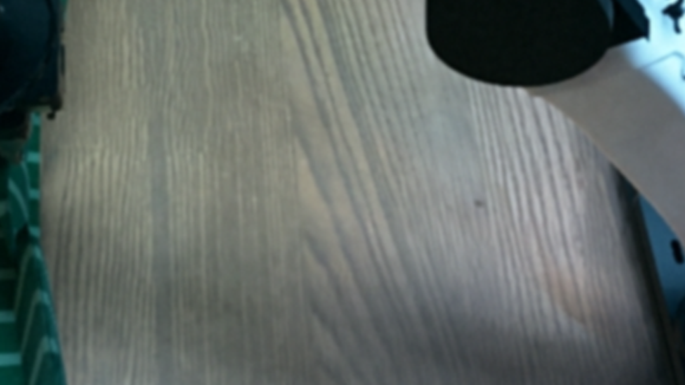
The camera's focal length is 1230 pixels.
Q: So how far is the point at x=288, y=104 from the point at x=21, y=325 (centimetres)?
A: Estimated: 23.0 centimetres.
Q: What's the camera depth reading for the point at x=640, y=158 (centimetres)?
A: Its depth is about 52.1 centimetres.
Q: How far does the camera sit from the point at x=155, y=184 (centimetres)?
A: Depth: 74.8 centimetres.
Q: what depth is the point at x=585, y=85 at
In centimetres, please.
A: Roughly 46.7 centimetres.
Q: If I'm looking through this camera, how far away is the point at x=21, y=325 (centimetres)?
A: The camera is 66.3 centimetres from the point at x=21, y=325.
Q: I'm checking: the point at x=508, y=295 further than 40 centimetres from the camera?
A: Yep
Q: What's the z-distance of the point at x=432, y=94 from the camera (centimetres)?
A: Its depth is about 81.4 centimetres.
Q: What distance separates the point at x=585, y=85 from the point at x=155, y=184 (centimetres)?
A: About 35.0 centimetres, straight-line.
